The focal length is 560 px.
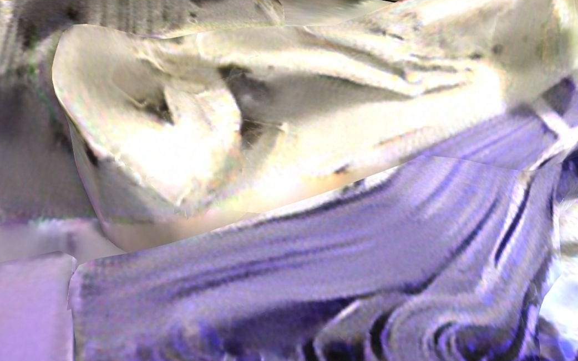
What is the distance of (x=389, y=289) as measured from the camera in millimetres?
255

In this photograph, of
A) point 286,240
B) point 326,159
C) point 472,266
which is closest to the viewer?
point 286,240

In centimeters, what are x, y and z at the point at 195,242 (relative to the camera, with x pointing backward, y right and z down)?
(-24.9, -4.1, 2.7)

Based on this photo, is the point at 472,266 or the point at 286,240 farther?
the point at 472,266

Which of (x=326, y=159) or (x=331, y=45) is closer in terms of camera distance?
(x=326, y=159)

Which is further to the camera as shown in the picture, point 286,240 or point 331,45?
point 331,45

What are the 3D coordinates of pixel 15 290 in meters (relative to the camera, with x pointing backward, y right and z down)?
(-0.218, -0.105, 0.042)

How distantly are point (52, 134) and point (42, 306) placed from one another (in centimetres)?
14.5

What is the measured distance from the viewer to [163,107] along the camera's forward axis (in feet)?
1.031

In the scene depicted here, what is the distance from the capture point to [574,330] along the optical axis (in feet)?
0.930

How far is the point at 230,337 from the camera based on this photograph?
22.2 centimetres

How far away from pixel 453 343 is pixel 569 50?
0.692 ft

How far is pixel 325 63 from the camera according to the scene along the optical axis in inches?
14.04

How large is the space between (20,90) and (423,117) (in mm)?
238

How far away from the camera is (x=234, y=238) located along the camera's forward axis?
254mm

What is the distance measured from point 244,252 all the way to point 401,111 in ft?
0.466

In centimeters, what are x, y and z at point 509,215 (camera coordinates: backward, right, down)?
(-31.4, 12.5, 2.0)

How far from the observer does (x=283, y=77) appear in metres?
0.350

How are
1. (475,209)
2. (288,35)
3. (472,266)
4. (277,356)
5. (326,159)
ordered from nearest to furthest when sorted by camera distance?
(277,356)
(472,266)
(475,209)
(326,159)
(288,35)

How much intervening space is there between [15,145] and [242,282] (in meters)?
0.172

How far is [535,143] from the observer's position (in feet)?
1.133

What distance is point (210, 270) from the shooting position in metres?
0.240

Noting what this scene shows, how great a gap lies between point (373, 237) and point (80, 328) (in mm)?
135
